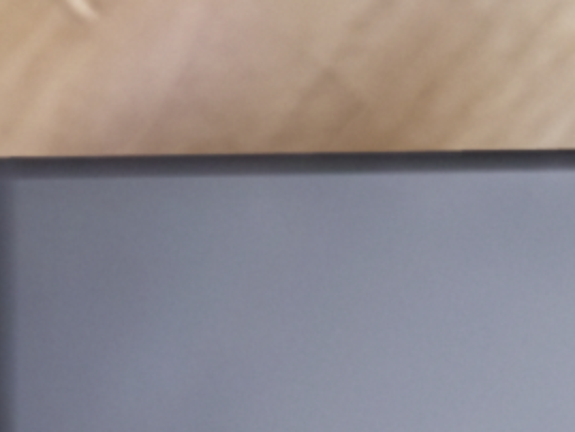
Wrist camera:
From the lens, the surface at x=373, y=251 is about 9 cm away.
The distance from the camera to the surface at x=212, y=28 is 21 cm.
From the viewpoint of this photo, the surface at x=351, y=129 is 21 cm away.
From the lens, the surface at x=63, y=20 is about 21 cm away.
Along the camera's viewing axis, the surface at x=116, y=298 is 9 cm out.
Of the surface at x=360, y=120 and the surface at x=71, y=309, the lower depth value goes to the surface at x=71, y=309.
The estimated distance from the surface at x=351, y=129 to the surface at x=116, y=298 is 12 cm.
